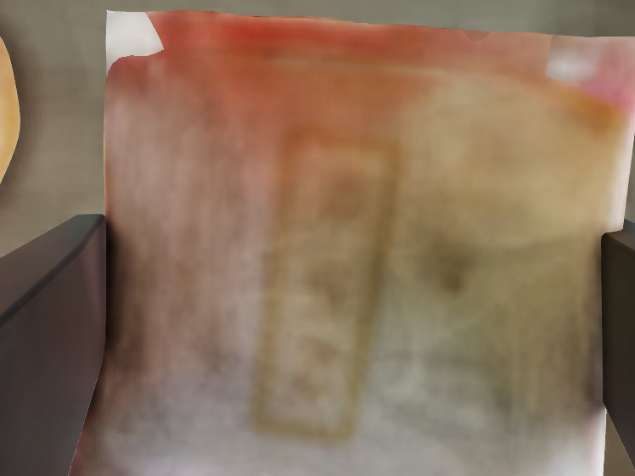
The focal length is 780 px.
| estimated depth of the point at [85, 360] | 0.098 meters |
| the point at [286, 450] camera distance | 0.102 meters |
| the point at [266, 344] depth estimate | 0.098 meters |
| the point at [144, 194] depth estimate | 0.103 meters |
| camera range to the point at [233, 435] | 0.102 meters |
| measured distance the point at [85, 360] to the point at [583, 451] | 0.066 meters |
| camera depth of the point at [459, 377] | 0.100 meters |
